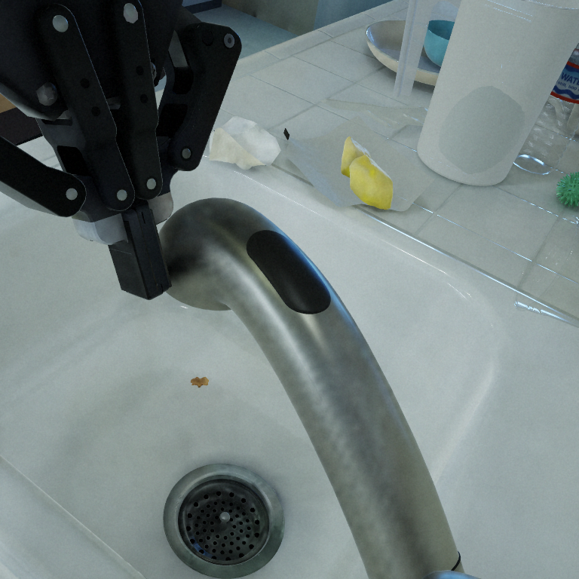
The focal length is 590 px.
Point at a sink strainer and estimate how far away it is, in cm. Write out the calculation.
Location: (216, 528)
Edge pixels: (177, 522), (269, 522)
Apparent size = 269 - 177 = 92 px
Actual size ~ 8.7 cm
Depth = focal length * actual size / apparent size = 590 * 8.7 / 92 = 55.8 cm
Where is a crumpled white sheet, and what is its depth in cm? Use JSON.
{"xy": [249, 146], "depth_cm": 64.9}
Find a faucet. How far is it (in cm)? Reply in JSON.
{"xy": [245, 245], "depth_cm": 21.9}
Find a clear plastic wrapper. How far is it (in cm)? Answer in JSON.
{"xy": [384, 115], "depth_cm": 78.5}
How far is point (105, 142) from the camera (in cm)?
20.2
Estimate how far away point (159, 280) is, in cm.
23.4
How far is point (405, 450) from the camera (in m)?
0.190
